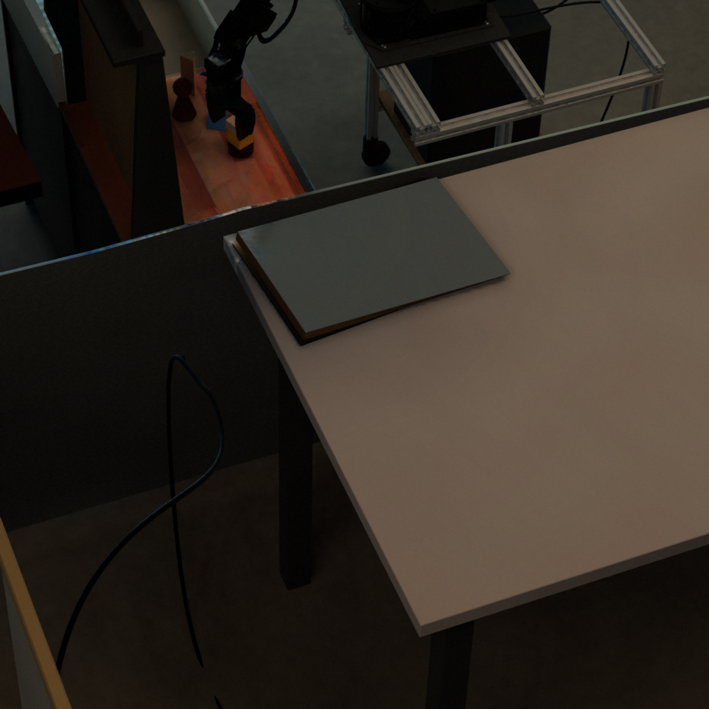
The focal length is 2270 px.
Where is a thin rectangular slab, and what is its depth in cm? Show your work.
Pixel: (422, 222)
Edges: (263, 290), (469, 219)
Apparent span = √((469 − 263)² + (290 − 219)²) = 218 px
Real span ≈ 31.1 cm
Distance from the camera = focal length × real span ÷ apparent span = 2270 × 31.1 ÷ 218 = 323.8 cm
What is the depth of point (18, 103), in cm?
398.5
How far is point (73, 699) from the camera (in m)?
3.460
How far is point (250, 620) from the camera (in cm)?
356.4
